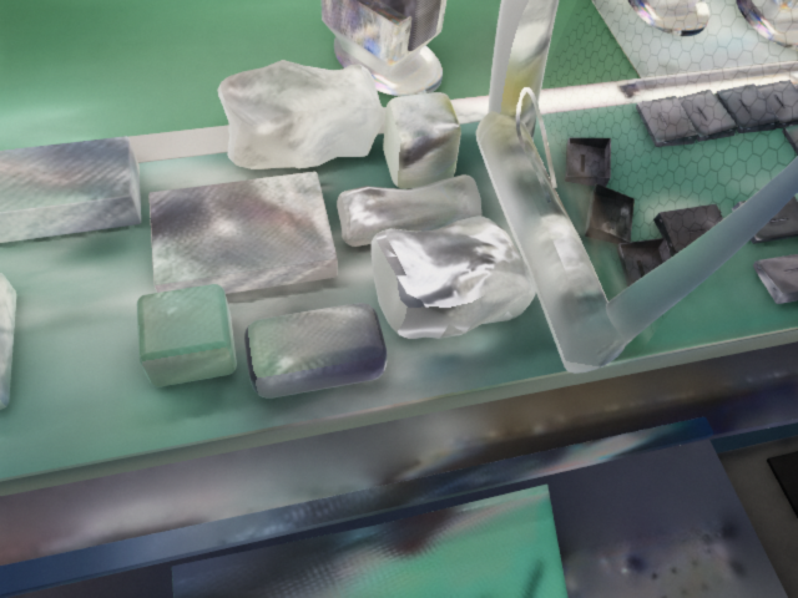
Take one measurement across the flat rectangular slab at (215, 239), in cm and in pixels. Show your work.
Physical size ≈ 18.9 cm
Endpoints: (152, 247), (329, 225)
Apparent size = √((329 − 152)² + (247 − 225)²) = 178 px
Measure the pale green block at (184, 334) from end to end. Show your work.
Physical size ≈ 8.6 cm
Endpoints: (138, 342), (231, 328)
Apparent size = √((231 − 138)² + (342 − 328)²) = 94 px
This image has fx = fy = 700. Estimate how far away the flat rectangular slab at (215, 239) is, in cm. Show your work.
Distance = focal length × physical size / apparent size = 700 × 18.9 / 178 = 74.3 cm
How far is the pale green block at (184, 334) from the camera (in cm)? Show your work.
Distance = focal length × physical size / apparent size = 700 × 8.6 / 94 = 64.0 cm
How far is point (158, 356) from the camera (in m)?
0.644
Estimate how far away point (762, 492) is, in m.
1.228
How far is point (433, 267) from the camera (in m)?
0.702
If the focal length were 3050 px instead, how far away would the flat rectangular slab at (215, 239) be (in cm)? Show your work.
Distance = focal length × physical size / apparent size = 3050 × 18.9 / 178 = 323.8 cm
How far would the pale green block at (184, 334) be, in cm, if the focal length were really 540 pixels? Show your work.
Distance = focal length × physical size / apparent size = 540 × 8.6 / 94 = 49.4 cm
